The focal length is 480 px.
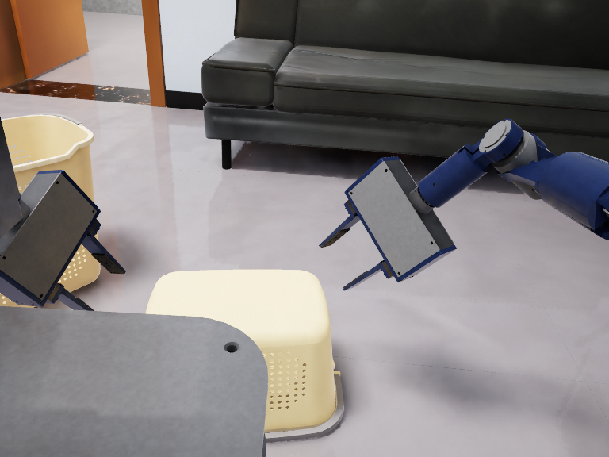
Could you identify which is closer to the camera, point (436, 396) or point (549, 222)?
point (436, 396)

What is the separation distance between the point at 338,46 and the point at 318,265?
1051 millimetres

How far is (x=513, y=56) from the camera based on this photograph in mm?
1831

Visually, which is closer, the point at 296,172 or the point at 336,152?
the point at 296,172

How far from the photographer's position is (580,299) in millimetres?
1121

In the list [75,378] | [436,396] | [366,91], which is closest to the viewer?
[75,378]

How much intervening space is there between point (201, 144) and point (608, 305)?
1.413m

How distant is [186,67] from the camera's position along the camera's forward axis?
217.7 centimetres

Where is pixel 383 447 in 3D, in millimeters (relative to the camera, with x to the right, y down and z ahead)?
(121, 338, 746)

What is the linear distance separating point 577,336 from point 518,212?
57.9 cm

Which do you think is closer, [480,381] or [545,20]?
[480,381]

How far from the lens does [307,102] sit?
1.472m

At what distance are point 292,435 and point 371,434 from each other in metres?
0.127

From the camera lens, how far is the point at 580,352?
96.3cm

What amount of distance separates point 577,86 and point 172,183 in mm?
1302

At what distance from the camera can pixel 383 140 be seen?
4.999 feet

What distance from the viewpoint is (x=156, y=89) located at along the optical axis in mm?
2221

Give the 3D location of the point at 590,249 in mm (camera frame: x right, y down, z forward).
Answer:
(784, 58, 1330)

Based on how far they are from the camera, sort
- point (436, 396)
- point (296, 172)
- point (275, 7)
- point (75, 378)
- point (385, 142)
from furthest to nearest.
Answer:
point (275, 7)
point (296, 172)
point (385, 142)
point (436, 396)
point (75, 378)

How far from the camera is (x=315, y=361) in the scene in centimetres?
71.9

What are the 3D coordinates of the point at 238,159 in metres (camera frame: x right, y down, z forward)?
(-0.238, -0.247, 1.745)

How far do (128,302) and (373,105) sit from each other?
898 millimetres

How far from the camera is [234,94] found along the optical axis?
148.2 centimetres
